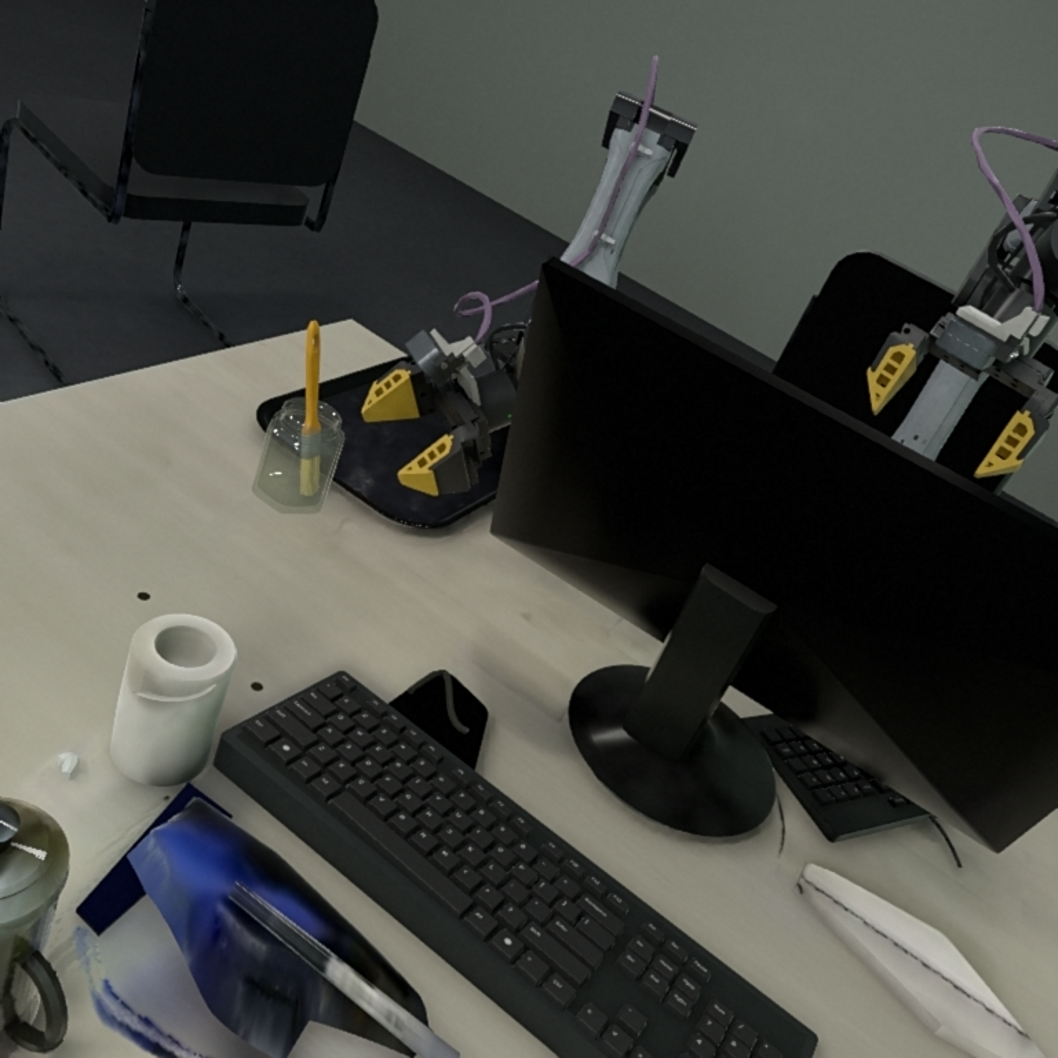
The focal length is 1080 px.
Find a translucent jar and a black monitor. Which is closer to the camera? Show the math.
Translucent jar: pixel (291, 460), depth ≈ 99.8 cm
Black monitor: pixel (783, 583), depth ≈ 76.2 cm
Comparison: 76.2 < 99.8
Closer: black monitor
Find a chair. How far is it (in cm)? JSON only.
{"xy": [251, 73], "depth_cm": 207.6}
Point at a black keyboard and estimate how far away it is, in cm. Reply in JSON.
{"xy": [416, 864], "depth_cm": 71.7}
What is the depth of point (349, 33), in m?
2.163
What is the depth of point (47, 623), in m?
0.815
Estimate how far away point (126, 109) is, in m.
2.478
